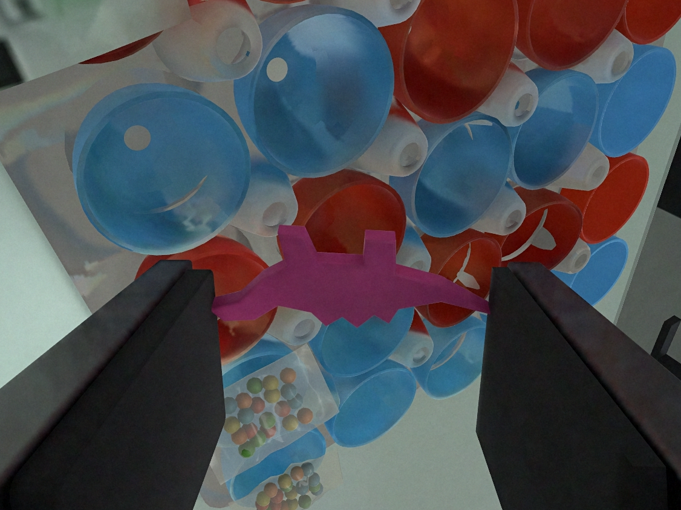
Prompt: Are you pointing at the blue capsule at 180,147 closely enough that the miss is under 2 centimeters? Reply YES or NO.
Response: NO.

